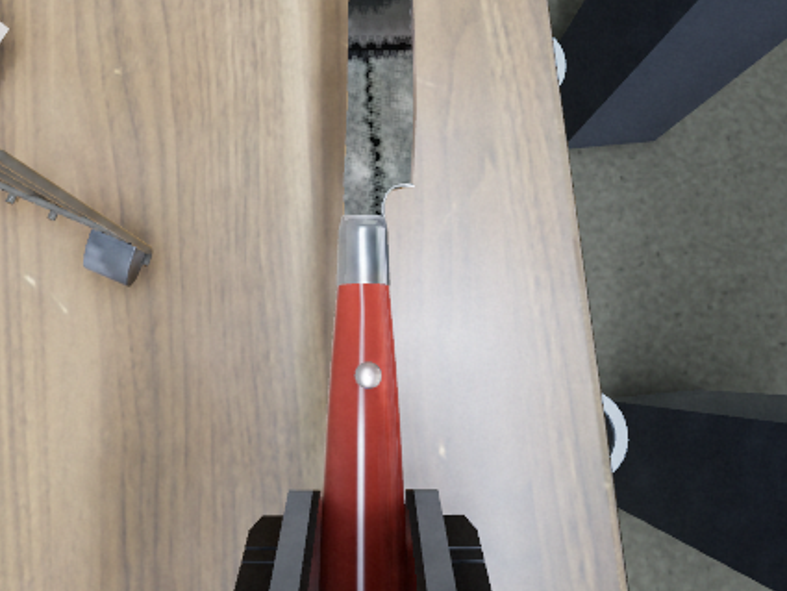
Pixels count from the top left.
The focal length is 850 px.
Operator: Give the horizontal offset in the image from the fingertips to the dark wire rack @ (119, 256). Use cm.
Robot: 9.5cm to the left.
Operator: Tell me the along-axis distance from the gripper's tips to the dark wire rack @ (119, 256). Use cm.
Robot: 16.2cm.
